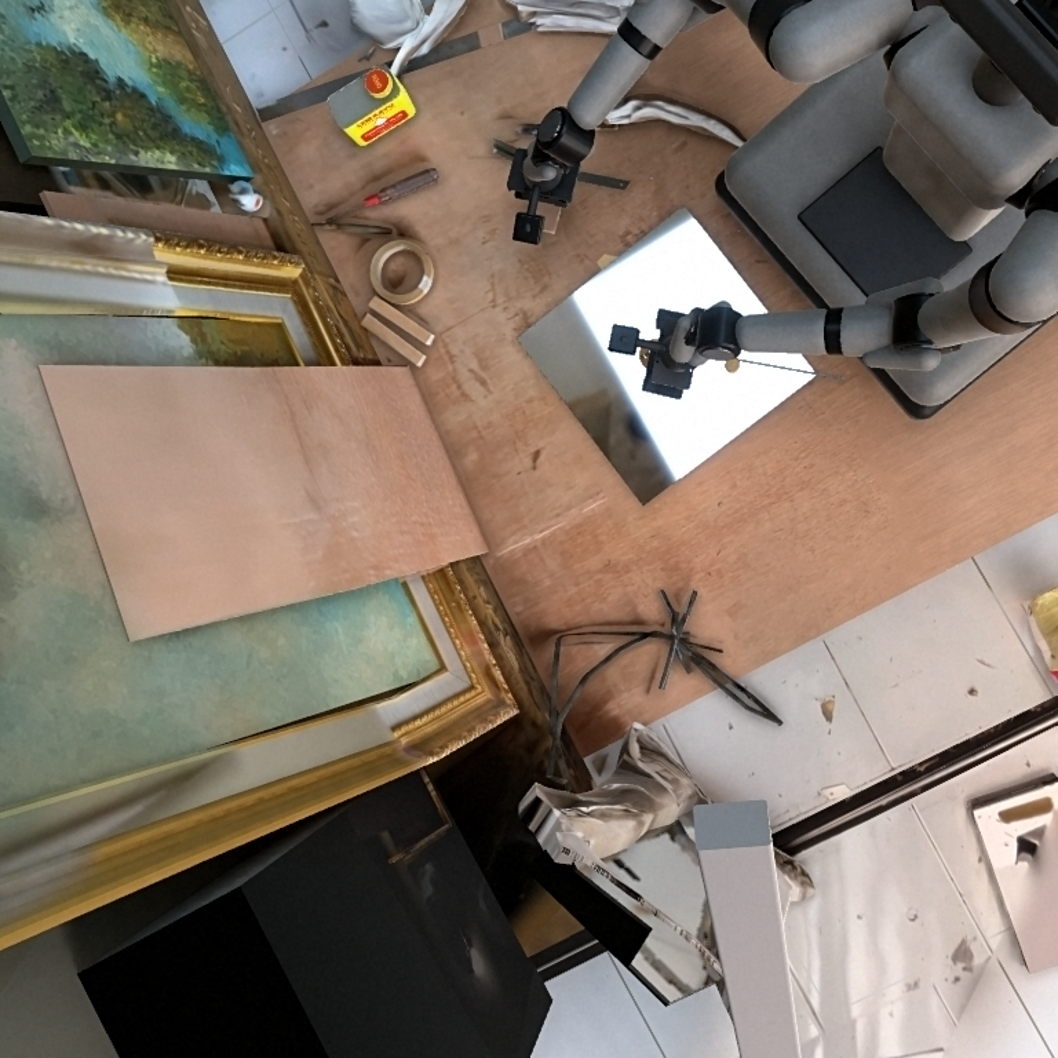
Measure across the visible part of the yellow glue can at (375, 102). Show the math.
Actual span ≈ 12.0 cm
Opposite edges: (339, 126), (402, 86)
Span in pixels = √((402 - 339)² + (126 - 86)²) = 75 px
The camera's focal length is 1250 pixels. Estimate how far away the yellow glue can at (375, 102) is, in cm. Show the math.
Depth = focal length · actual span / span in pixels = 1250 · 12.0 / 75 = 200.0 cm
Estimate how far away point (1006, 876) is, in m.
1.90
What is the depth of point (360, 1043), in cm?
135.2
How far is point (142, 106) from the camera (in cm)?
189.8
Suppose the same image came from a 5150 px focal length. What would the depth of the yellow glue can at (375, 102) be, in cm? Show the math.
Depth = focal length · actual span / span in pixels = 5150 · 12.0 / 75 = 824.0 cm
